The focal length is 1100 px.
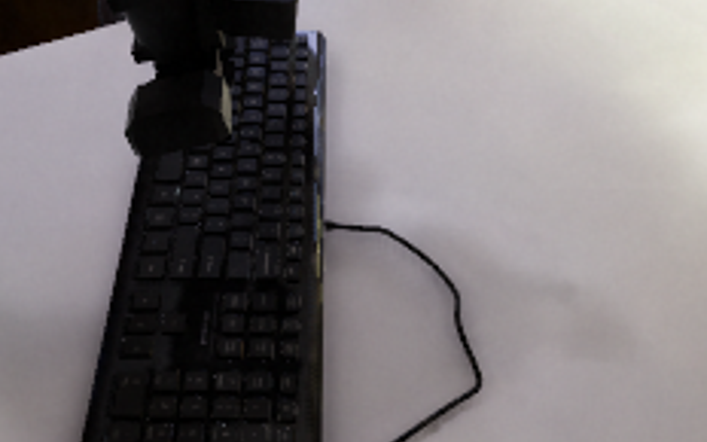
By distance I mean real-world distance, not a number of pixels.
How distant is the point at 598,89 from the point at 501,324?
11.62 inches

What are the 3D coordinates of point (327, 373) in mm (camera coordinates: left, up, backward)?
(17, -96, -716)

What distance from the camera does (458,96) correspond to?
938 mm

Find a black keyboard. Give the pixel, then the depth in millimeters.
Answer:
(196,248), 755 millimeters

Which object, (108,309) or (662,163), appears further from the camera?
(662,163)

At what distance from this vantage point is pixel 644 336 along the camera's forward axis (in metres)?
0.772

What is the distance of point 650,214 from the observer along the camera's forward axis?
86.0 centimetres

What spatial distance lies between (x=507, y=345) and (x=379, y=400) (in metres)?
0.101

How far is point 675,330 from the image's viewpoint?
0.779 metres

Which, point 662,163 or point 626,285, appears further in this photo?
point 662,163

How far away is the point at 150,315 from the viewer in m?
0.709

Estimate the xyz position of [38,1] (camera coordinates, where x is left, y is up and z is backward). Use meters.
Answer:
(0.657, 0.456, -2.230)

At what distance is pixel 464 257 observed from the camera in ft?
2.638

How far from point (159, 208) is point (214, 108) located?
0.514ft

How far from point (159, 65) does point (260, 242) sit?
143mm

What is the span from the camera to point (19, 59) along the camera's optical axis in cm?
90.6

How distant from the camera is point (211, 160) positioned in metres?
0.821

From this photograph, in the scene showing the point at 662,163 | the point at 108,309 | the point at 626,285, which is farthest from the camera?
the point at 662,163
